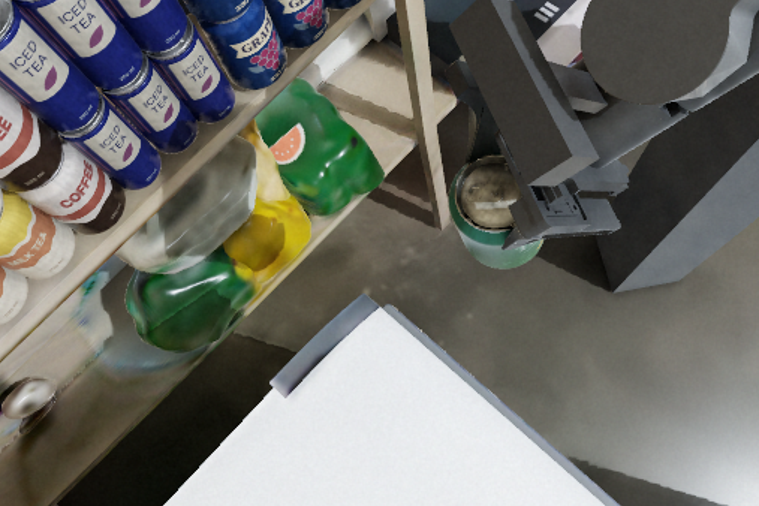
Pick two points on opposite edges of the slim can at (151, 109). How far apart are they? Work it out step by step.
Real size ~ 5.0 cm
Edges: (133, 125), (173, 91)
Apparent size = sqrt((173 - 133)**2 + (125 - 91)**2) = 52 px
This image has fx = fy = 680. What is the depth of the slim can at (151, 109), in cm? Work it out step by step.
Distance from the camera = focal length * real size / apparent size = 680 * 5.0 / 52 = 65.4 cm
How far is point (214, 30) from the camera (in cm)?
62.9
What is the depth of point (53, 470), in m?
1.04
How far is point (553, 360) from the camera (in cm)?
142.7
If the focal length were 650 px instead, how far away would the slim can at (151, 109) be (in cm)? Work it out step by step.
Distance from the camera = focal length * real size / apparent size = 650 * 5.0 / 52 = 62.5 cm
